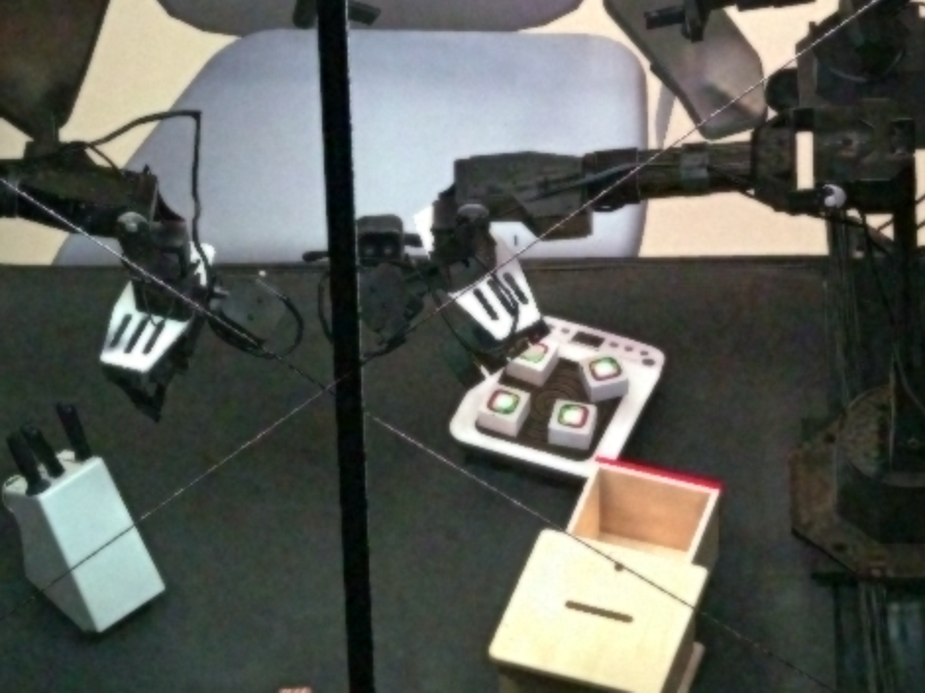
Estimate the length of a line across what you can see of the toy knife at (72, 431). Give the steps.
True span ≈ 5.4 cm
Edge pixels: (72, 402), (74, 463)
Span in the image = √((74 - 72)² + (463 - 402)²) = 61 px
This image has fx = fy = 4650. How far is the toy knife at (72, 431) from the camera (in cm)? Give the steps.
Distance = focal length × true span / span in the image = 4650 × 5.4 / 61 = 411.6 cm
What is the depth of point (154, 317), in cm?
387.0
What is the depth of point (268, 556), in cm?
409.0
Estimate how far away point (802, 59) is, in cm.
451.1
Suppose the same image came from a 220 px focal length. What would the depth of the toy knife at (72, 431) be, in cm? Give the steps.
Distance = focal length × true span / span in the image = 220 × 5.4 / 61 = 19.5 cm
